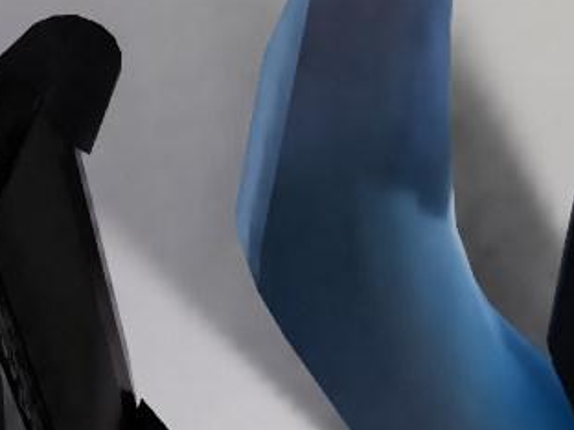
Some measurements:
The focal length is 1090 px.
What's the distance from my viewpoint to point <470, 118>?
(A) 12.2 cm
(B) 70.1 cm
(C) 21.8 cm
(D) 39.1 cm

(C) 21.8 cm

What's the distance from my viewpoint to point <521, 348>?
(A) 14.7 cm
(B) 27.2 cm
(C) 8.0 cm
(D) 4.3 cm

(A) 14.7 cm

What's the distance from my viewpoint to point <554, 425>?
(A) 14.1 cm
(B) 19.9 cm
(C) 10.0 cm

(A) 14.1 cm

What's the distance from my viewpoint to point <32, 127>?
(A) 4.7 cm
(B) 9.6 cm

(B) 9.6 cm

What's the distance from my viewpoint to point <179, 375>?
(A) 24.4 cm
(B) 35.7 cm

(A) 24.4 cm

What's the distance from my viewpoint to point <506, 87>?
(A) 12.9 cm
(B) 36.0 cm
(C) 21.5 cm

(C) 21.5 cm

